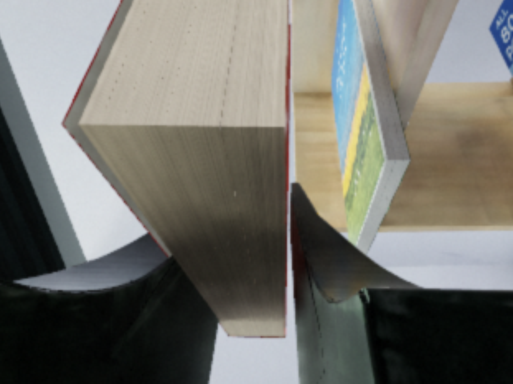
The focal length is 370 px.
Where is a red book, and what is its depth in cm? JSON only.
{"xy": [218, 152], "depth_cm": 4.3}
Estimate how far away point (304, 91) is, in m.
0.466
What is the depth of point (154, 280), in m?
0.064
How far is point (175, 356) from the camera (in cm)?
7.7
